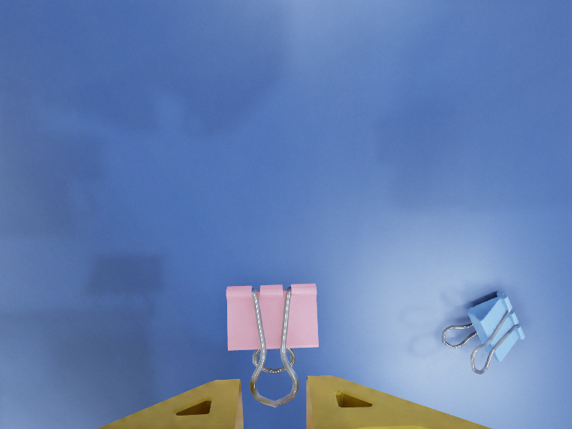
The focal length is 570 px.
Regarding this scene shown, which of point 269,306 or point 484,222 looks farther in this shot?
point 484,222

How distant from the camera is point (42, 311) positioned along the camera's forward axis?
0.451 feet

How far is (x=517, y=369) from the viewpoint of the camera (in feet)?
0.499

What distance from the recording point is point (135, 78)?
0.112 m

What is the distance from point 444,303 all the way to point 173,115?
79mm

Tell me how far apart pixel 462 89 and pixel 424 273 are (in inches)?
1.76

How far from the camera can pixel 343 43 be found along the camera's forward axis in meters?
0.110

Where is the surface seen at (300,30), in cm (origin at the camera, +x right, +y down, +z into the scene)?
(0.3, -3.5, 10.8)

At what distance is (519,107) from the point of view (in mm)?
117

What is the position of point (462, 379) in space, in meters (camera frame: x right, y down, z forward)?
(0.047, 0.044, 0.153)

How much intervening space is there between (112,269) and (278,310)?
5.6 centimetres

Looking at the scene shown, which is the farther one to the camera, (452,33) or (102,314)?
(102,314)

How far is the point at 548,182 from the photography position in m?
0.126

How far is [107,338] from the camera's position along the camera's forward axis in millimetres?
142

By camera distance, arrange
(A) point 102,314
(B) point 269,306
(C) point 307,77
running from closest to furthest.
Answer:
(B) point 269,306, (C) point 307,77, (A) point 102,314

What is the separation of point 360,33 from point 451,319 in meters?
0.075

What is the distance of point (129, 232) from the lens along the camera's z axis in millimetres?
128
